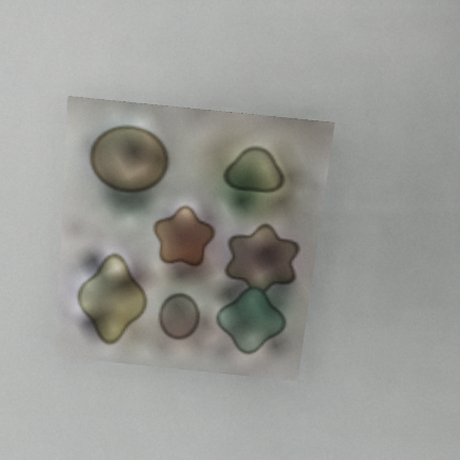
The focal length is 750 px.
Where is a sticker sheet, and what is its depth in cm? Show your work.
Position in the image: (183, 230)
Opposite edges: (175, 368), (201, 109)
Apparent size = √((201 − 175)² + (368 − 109)²) = 260 px
Physical size ≈ 7.5 cm
Depth = focal length × physical size ÷ apparent size = 750 × 7.5 ÷ 260 = 21.6 cm
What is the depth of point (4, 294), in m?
0.219
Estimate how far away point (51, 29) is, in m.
0.199
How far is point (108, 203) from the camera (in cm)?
20.8
